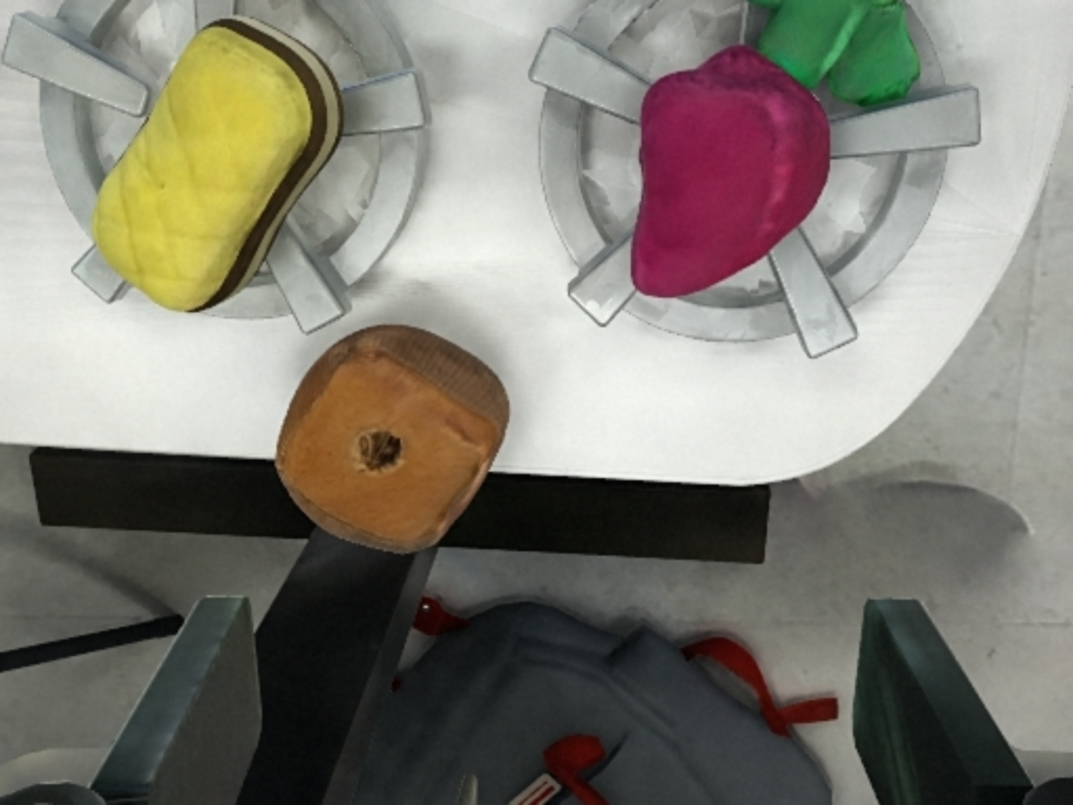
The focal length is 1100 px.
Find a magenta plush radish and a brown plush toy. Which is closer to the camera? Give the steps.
Magenta plush radish: at (742, 116), depth ~ 30.5 cm
Brown plush toy: at (443, 411), depth ~ 34.8 cm
Depths: 30.5 < 34.8
Answer: magenta plush radish
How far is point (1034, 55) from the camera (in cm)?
34.4
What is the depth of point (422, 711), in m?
0.944
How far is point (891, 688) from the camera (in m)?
0.127
